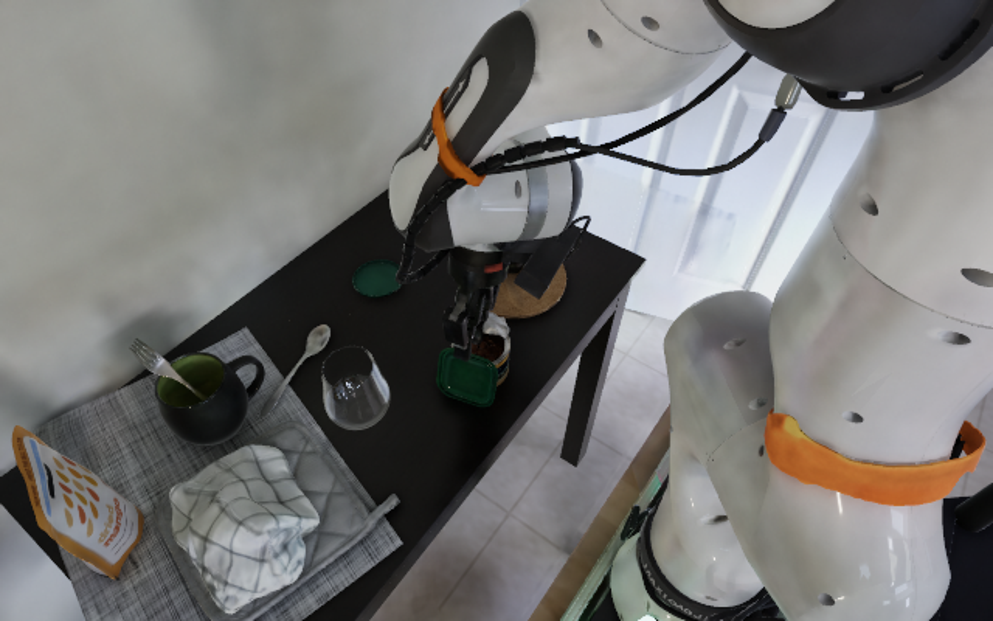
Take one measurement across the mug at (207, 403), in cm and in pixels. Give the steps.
Real size ~ 11.9 cm
Edge pixels: (205, 445), (211, 354)
Size in the image = sqrt((211 - 205)**2 + (445 - 354)**2) = 91 px
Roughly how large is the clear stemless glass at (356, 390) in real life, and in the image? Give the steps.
Real size ~ 11.2 cm
Edge pixels: (353, 346), (359, 430)
Size in the image = sqrt((359 - 353)**2 + (430 - 346)**2) = 84 px
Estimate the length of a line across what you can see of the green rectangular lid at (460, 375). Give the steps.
Real size ~ 8.9 cm
Edge pixels: (437, 369), (496, 386)
Size in the image = sqrt((496 - 437)**2 + (386 - 369)**2) = 61 px
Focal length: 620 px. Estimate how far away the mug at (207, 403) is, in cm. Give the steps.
Distance from the camera = focal length * real size / size in the image = 620 * 11.9 / 91 = 81.1 cm
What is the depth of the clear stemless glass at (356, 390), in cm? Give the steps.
Distance from the camera = focal length * real size / size in the image = 620 * 11.2 / 84 = 82.7 cm
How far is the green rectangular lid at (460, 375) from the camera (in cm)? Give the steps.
Distance from the camera = focal length * real size / size in the image = 620 * 8.9 / 61 = 90.5 cm
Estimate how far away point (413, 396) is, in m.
0.903
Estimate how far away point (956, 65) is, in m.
0.204
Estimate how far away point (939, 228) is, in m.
0.244
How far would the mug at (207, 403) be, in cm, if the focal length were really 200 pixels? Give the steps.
Distance from the camera = focal length * real size / size in the image = 200 * 11.9 / 91 = 26.2 cm
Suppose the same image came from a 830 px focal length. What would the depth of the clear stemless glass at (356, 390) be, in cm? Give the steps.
Distance from the camera = focal length * real size / size in the image = 830 * 11.2 / 84 = 110.7 cm
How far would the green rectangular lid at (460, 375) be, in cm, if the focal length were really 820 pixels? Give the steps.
Distance from the camera = focal length * real size / size in the image = 820 * 8.9 / 61 = 119.6 cm
